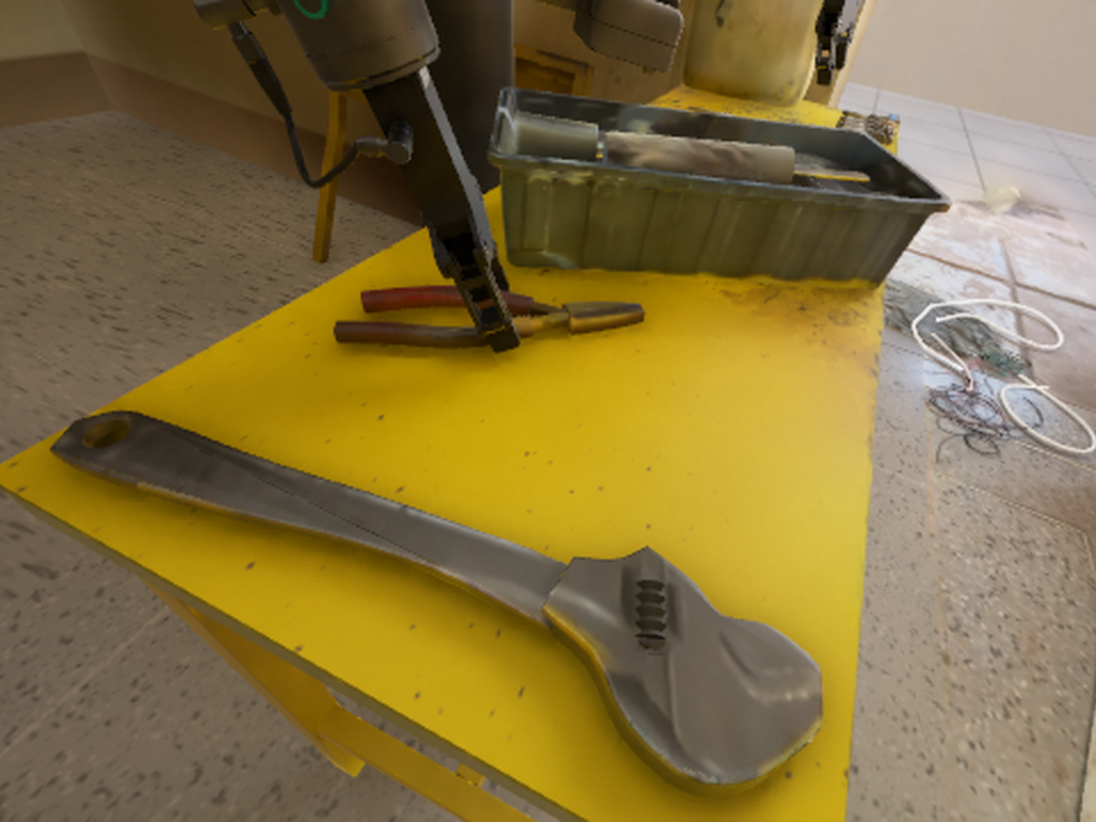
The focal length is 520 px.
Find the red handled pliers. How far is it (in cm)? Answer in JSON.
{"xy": [601, 316], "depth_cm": 35.8}
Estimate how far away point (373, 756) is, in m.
0.48
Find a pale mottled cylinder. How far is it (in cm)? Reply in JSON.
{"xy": [663, 156], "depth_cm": 35.6}
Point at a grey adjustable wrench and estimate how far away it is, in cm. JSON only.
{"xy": [663, 690], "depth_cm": 18.3}
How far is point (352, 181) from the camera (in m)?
1.64
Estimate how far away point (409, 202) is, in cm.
157.8
